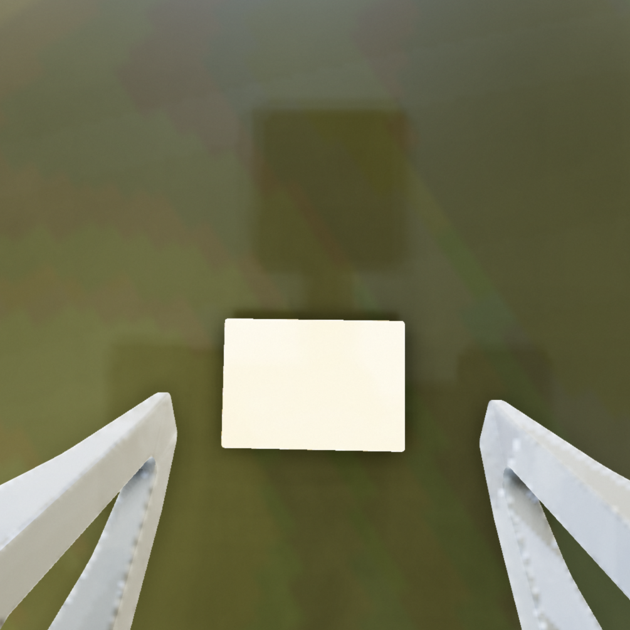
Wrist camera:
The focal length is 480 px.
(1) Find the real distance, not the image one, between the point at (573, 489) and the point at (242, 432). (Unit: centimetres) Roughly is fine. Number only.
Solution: 8
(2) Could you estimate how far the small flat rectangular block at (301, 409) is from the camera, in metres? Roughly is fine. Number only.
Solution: 0.13
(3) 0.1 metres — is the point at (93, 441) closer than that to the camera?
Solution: Yes.
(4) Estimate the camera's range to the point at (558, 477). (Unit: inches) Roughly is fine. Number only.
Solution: 3
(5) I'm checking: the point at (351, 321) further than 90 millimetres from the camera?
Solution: Yes.
